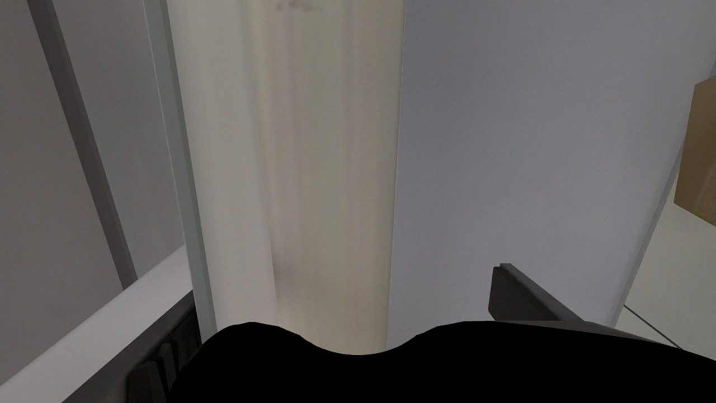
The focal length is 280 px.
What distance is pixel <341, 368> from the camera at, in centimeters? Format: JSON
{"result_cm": 1.6}
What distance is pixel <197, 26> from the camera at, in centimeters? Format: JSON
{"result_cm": 6.2}
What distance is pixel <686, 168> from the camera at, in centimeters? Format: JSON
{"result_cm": 33.1}
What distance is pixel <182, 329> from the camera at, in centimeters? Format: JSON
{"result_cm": 6.9}
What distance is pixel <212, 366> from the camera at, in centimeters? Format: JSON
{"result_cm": 1.6}
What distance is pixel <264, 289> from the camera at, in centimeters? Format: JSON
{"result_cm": 10.8}
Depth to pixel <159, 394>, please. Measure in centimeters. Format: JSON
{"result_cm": 6.0}
